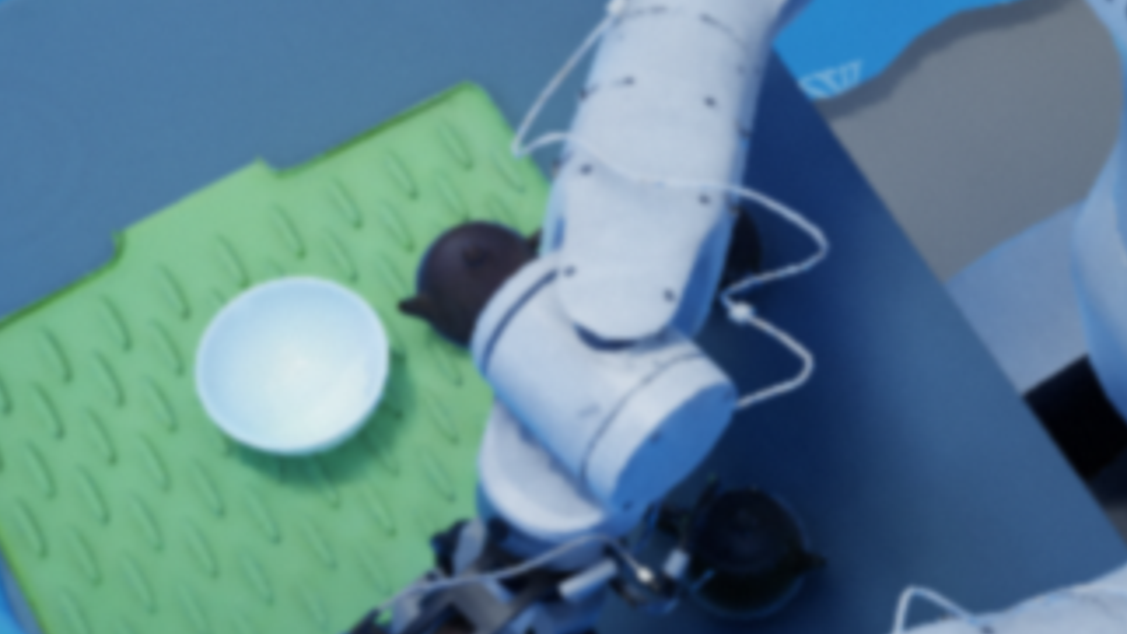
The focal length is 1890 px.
A grasp on the white bowl requires a jaw opening of about 110 mm.
The z-distance from the camera to the white bowl is 1156 mm.
